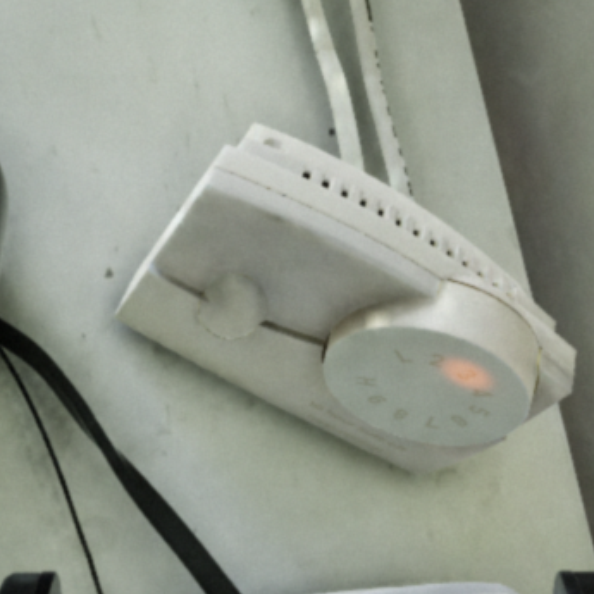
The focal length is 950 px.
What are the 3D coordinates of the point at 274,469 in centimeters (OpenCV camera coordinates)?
(-0.6, 4.9, 27.2)

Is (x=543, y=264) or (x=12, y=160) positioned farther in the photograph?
(x=543, y=264)

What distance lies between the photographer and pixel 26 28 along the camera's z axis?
0.283m

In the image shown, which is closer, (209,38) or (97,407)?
(97,407)

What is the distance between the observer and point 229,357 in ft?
0.846

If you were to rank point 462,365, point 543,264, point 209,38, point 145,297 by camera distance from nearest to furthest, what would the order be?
point 462,365 < point 145,297 < point 209,38 < point 543,264

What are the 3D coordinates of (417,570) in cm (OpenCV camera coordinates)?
(3.6, 8.1, 27.9)

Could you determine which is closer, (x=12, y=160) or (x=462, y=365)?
(x=462, y=365)

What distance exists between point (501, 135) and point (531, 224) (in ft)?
0.144

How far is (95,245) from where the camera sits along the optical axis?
0.271 meters

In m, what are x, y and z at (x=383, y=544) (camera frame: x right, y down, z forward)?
(0.025, 0.073, 0.278)

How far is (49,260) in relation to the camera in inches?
10.40

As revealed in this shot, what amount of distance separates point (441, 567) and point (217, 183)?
0.142 metres

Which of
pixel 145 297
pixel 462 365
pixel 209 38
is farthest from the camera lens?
pixel 209 38

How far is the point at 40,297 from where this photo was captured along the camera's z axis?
0.260 metres

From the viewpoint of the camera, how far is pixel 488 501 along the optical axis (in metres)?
0.296

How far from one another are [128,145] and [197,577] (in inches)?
5.23

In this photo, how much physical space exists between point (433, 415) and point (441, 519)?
5.8 cm

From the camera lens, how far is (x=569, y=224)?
0.380 m

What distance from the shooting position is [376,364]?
0.764 ft

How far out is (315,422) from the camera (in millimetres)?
276

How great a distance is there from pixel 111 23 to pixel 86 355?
0.344 feet

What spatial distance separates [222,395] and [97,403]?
36 mm
